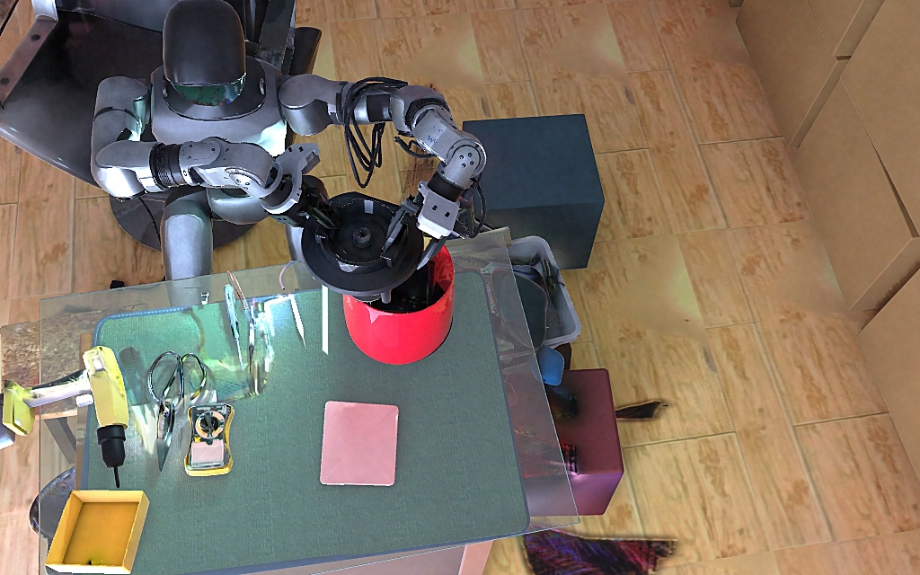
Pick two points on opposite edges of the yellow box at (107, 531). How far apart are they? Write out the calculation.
Physical size: about 12.6 cm
Endpoints: (56, 530), (141, 532)
Size in the image = sqrt((141 - 56)^2 + (532 - 530)^2) = 85 px
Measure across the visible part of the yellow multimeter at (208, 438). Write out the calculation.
Physical size: about 12.3 cm
Endpoints: (207, 475), (210, 403)
Size in the image = sqrt((210 - 207)^2 + (475 - 403)^2) = 72 px
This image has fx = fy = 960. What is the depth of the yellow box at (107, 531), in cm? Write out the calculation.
Depth = focal length * physical size / size in the image = 960 * 12.6 / 85 = 142.3 cm
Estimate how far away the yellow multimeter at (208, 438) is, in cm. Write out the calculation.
Depth = focal length * physical size / size in the image = 960 * 12.3 / 72 = 164.0 cm
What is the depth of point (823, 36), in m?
2.604
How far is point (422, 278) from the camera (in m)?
1.703
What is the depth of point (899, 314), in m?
2.361
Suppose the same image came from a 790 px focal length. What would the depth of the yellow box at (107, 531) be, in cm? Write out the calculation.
Depth = focal length * physical size / size in the image = 790 * 12.6 / 85 = 117.1 cm
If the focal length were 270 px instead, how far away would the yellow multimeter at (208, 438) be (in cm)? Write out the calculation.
Depth = focal length * physical size / size in the image = 270 * 12.3 / 72 = 46.1 cm
